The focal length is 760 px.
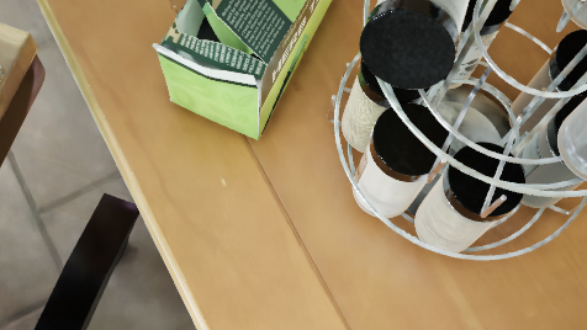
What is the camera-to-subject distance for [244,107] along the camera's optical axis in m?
0.491

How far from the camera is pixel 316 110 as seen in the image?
0.549 metres

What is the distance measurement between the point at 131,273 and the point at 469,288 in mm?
974

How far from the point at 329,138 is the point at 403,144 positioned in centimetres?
12.1

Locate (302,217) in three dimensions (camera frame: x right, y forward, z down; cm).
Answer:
(0.6, 52.2, 3.6)

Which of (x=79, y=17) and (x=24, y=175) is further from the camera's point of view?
(x=24, y=175)

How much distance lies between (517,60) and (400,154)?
199 millimetres

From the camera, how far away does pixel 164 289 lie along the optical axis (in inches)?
54.39

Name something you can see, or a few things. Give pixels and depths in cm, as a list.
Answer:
- wire spice rack (485, 124): 54.4 cm

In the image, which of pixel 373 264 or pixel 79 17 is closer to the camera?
pixel 373 264

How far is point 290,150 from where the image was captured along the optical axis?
1.764 feet

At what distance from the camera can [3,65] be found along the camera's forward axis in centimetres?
65.7

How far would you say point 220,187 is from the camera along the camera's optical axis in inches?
20.68

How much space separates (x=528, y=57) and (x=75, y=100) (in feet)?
3.599

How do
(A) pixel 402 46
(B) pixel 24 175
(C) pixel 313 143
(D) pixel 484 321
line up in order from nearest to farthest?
1. (A) pixel 402 46
2. (D) pixel 484 321
3. (C) pixel 313 143
4. (B) pixel 24 175

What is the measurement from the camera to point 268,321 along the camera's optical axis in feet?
1.631

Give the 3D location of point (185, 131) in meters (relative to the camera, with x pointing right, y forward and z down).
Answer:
(-0.076, 0.537, -0.024)

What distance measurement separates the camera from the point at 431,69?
35.1 cm
